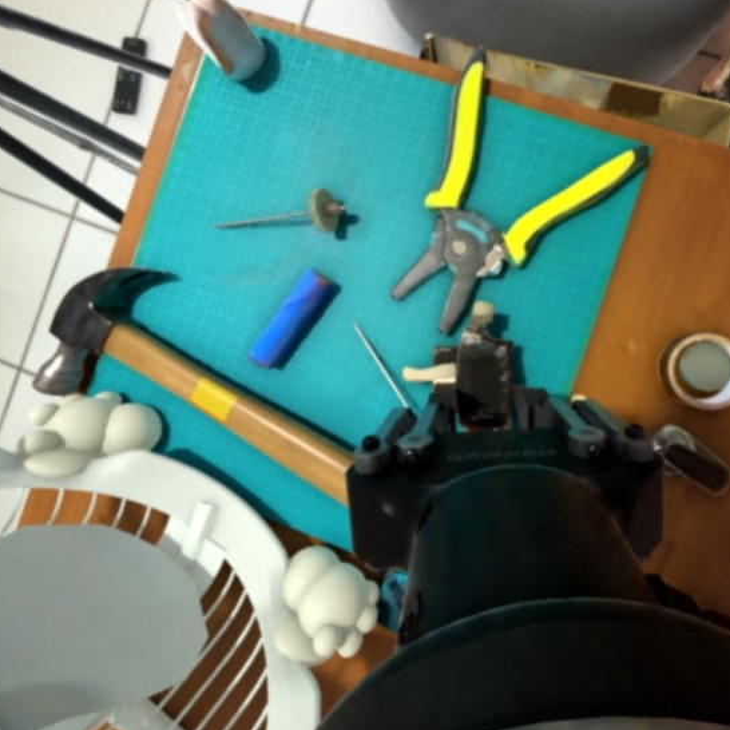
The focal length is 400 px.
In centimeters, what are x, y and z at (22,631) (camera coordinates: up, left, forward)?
(-11.5, 14.2, 23.6)

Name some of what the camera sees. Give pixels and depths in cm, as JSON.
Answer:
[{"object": "dark brown motor", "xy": [475, 376], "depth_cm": 21.5}, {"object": "yellow wire stripper", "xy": [463, 235], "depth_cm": 22.9}]

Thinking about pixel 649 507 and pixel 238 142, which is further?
pixel 238 142

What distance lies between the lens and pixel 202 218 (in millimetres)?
295

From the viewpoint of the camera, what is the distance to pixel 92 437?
291 mm

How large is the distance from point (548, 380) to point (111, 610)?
262mm

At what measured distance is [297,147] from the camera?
26.9cm

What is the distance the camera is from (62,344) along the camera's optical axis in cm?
31.1

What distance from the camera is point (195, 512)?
0.283 metres

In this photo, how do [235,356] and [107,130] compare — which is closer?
[235,356]

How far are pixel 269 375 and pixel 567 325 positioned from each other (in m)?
0.196

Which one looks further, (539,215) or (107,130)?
(107,130)

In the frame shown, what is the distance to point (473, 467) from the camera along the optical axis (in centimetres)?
11.3

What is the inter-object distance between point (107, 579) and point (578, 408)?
0.260 m

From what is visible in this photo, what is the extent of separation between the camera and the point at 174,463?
288 mm

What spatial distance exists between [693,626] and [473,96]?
26.8 cm

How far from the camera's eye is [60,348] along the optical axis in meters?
0.312

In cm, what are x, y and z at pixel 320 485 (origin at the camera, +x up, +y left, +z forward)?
(-6.7, 1.8, 25.2)
